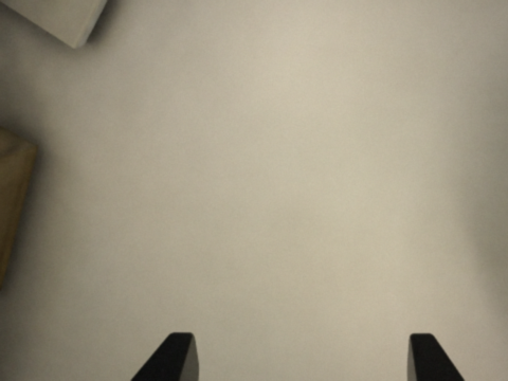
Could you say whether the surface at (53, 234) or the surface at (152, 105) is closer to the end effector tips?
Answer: the surface at (152, 105)
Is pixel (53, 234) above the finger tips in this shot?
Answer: yes
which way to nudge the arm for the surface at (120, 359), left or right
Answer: left
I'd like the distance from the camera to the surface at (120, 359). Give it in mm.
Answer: about 292 millimeters
